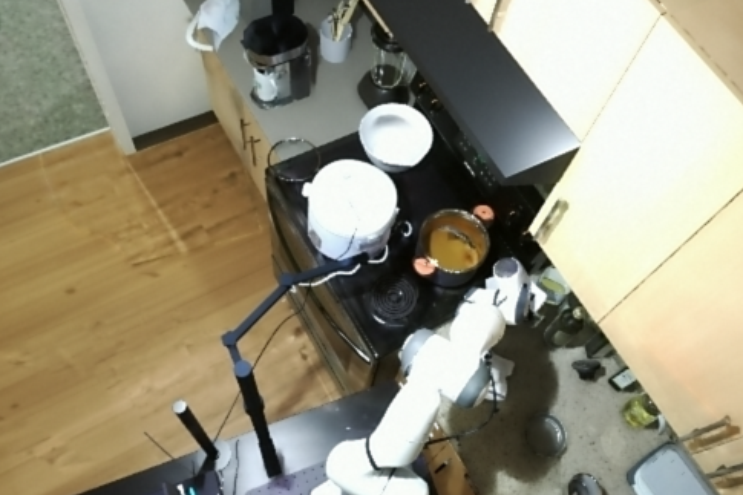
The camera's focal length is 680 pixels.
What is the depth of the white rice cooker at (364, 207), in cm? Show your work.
Actual size ~ 26.7 cm
Endpoints: (308, 216), (396, 203)
Size in pixels = sqrt((396 - 308)**2 + (216 - 203)**2) = 89 px
Depth = focal length * actual size / size in pixels = 680 * 26.7 / 89 = 204.0 cm
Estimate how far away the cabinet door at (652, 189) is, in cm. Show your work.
Actual size ~ 29.4 cm
Endpoints: (593, 124), (693, 235)
Size in pixels = sqrt((693 - 593)**2 + (235 - 124)**2) = 149 px
Depth = focal length * actual size / size in pixels = 680 * 29.4 / 149 = 134.2 cm
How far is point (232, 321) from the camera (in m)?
2.964
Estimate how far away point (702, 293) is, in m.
1.318
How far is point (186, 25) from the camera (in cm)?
279.8
